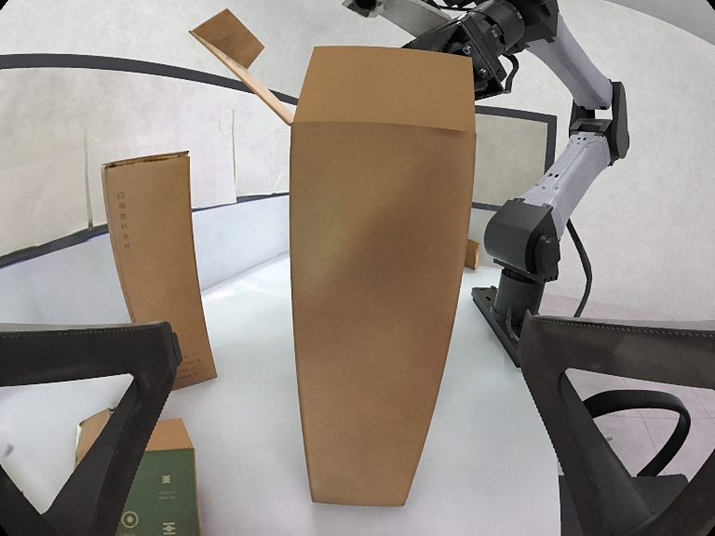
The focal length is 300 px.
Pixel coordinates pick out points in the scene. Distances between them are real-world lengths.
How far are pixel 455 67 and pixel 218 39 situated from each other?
9.5 cm

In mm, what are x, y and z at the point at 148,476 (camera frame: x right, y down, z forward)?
(-120, 120, 115)

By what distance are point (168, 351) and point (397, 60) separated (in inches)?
4.03

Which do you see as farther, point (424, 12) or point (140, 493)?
point (424, 12)

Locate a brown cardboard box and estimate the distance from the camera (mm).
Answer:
(370, 400), 119 mm

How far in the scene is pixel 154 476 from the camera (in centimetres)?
11.7

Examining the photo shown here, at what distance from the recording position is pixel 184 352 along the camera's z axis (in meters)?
0.23

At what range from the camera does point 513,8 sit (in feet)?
0.65

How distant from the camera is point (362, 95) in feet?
0.26

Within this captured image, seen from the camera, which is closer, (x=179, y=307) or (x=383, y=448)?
(x=383, y=448)

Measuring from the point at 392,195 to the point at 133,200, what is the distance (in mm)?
199

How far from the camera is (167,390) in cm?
6.3

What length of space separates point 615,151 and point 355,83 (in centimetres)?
46.8

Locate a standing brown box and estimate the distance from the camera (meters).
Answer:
[142,217], 0.187 meters

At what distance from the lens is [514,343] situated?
303 mm

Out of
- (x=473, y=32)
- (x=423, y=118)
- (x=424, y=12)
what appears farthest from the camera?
(x=424, y=12)

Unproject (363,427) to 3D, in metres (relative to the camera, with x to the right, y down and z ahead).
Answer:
(0.003, 0.072, 0.124)

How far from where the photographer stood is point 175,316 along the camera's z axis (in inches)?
8.73

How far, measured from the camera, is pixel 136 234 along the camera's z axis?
18.7 cm
